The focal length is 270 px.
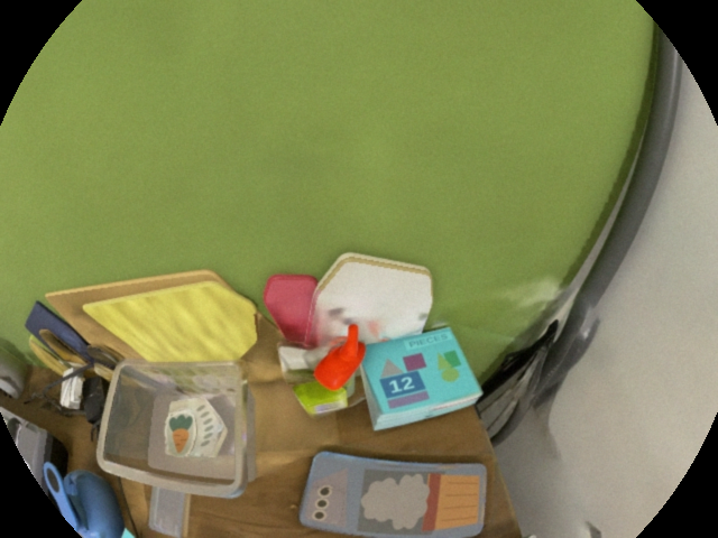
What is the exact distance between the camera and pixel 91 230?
10.5cm

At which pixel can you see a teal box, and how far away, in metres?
(394, 374), 0.204 metres

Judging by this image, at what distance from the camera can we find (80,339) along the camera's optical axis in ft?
0.524

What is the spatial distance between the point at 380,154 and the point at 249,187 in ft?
0.216

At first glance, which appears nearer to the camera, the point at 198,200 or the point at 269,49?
the point at 269,49

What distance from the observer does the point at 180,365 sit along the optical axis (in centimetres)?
20.0

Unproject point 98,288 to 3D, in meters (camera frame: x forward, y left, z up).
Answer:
(0.131, 0.196, -0.015)

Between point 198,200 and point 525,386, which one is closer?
point 198,200

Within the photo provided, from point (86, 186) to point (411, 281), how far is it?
8.45 inches

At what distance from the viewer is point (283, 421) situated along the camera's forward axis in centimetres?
22.6

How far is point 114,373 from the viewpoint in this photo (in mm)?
178

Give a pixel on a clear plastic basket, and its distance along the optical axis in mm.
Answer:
(158, 386), 215 mm

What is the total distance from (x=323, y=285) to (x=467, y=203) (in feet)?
0.332

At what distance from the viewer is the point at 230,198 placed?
120 millimetres

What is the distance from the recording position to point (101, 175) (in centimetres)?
8.8

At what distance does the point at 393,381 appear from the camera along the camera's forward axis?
0.655 feet

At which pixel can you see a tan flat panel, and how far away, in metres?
[63, 298], 0.126 metres

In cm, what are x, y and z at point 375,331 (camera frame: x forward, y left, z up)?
(20.9, -1.3, -5.0)

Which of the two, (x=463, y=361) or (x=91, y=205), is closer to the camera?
(x=91, y=205)

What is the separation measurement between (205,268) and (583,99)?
0.266 meters
